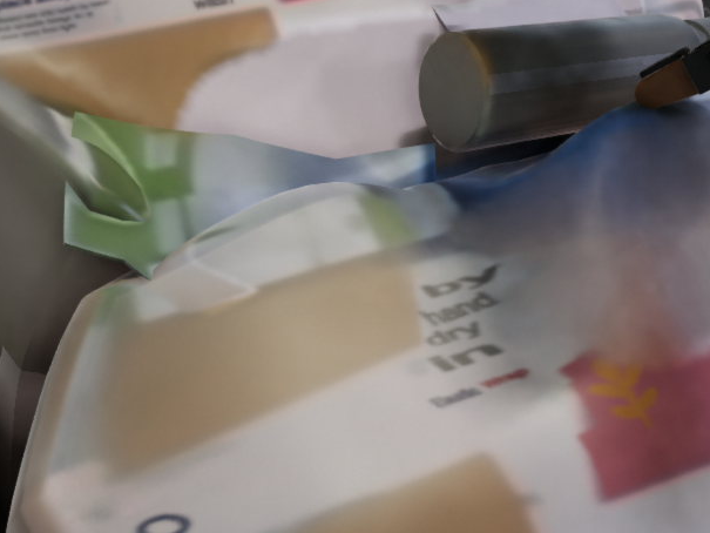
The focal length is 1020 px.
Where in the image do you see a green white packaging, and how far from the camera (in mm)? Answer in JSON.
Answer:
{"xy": [214, 167], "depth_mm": 477}

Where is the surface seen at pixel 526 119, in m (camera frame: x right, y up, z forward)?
(0.085, 0.073, 0.514)

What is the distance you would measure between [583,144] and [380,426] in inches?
6.88

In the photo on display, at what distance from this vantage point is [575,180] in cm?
46.4

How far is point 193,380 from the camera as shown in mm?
394

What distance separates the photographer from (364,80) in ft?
1.810

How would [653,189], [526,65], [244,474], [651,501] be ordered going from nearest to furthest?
[244,474] < [651,501] < [653,189] < [526,65]

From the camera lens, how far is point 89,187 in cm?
42.4

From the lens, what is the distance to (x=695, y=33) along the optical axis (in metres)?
0.579

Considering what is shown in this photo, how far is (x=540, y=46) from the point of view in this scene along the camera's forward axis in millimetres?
516

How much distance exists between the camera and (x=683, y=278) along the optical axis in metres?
0.451

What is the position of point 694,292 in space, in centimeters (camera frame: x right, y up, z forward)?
(14.8, -1.2, 45.0)

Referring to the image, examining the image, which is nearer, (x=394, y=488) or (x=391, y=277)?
(x=394, y=488)

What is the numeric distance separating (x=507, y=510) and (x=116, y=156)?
0.226 metres

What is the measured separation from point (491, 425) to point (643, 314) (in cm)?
8.6

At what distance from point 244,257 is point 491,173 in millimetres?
153

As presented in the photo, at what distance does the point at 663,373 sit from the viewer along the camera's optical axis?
0.422m

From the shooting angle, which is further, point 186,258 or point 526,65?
point 526,65
